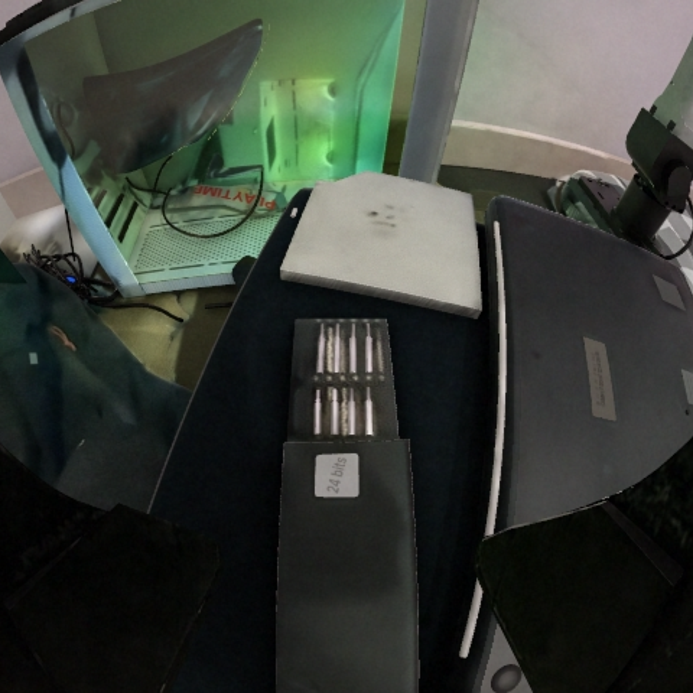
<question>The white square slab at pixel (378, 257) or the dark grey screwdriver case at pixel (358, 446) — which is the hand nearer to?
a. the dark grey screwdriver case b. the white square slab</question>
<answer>a. the dark grey screwdriver case</answer>
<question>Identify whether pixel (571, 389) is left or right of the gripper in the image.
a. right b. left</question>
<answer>a. right</answer>
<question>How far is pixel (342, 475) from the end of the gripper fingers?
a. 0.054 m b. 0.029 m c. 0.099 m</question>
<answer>a. 0.054 m</answer>
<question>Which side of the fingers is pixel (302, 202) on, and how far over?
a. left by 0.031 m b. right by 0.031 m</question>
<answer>a. left by 0.031 m</answer>
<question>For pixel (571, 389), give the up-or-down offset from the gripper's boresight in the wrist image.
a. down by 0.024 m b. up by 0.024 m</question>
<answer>b. up by 0.024 m</answer>
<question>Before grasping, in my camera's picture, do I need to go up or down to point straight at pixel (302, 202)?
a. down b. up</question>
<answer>b. up</answer>
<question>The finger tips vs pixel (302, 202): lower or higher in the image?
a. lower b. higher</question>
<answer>a. lower</answer>
